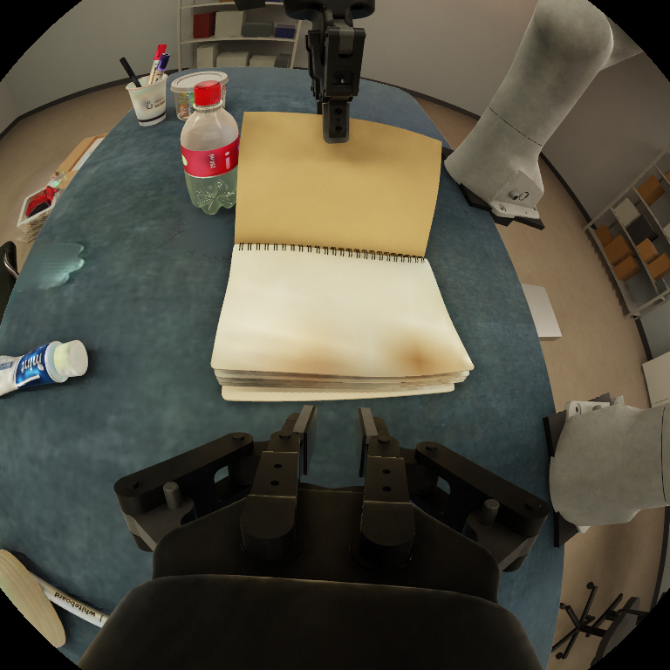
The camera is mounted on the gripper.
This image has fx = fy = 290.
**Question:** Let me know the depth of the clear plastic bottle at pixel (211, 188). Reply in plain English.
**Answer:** Maybe 9.4 inches.

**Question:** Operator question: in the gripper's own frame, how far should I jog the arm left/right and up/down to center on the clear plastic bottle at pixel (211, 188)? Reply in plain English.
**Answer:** In the end effector's frame, pointing the fingers straight at the clear plastic bottle at pixel (211, 188) calls for a shift of 4.9 inches left and 7.1 inches up.

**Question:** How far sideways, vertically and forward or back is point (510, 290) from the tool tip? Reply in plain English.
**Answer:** To get to point (510, 290): 9.1 inches right, 3.4 inches up and 8.2 inches forward.

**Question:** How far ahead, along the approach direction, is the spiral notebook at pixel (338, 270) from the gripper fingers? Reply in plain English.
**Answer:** It's 5.1 inches.

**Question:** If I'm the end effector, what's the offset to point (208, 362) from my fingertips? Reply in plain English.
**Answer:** Point (208, 362) is 4.2 inches left, 0.7 inches up and 2.9 inches forward.

